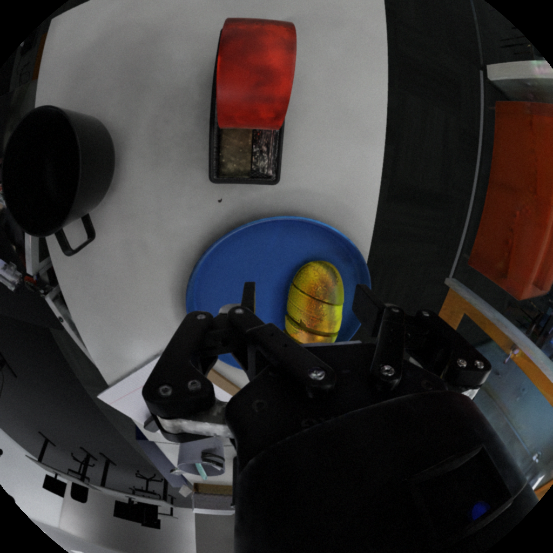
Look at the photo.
(1) For this image, determine the depth of the spot at pixel (267, 398).
Solution: 69 mm
(2) What's the 3D distance the spot at pixel (191, 108) to the container @ (230, 161)?
Solution: 76 mm
(3) What's the length of the vector from the red tape roll @ (249, 104) to the black pot @ (61, 158)?
Solution: 253 mm
(4) How far into the scene is the black pot @ (61, 158), counting from the camera?
Solution: 181 mm
(5) What is the distance between the camera and the container @ (230, 161)?
Solution: 227 mm
(6) How far is it from the spot at pixel (267, 398) over to the spot at pixel (248, 272)?
Solution: 228 mm
(7) How far from the camera would you say the red tape roll @ (249, 104) is?
Solution: 130 mm
